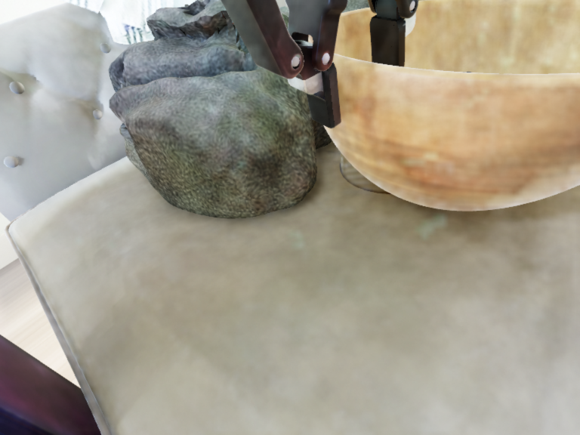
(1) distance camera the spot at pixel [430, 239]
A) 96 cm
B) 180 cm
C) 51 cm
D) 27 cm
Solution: D
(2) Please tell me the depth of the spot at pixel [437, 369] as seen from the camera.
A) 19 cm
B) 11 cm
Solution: A
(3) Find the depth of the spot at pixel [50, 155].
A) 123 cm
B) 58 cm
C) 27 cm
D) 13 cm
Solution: B
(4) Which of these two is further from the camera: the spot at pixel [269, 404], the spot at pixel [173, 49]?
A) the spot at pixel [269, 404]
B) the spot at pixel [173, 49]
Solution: B
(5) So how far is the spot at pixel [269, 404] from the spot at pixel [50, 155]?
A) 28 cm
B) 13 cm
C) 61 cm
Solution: C
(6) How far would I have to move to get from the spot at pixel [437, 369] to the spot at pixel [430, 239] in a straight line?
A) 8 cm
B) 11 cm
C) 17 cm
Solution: B
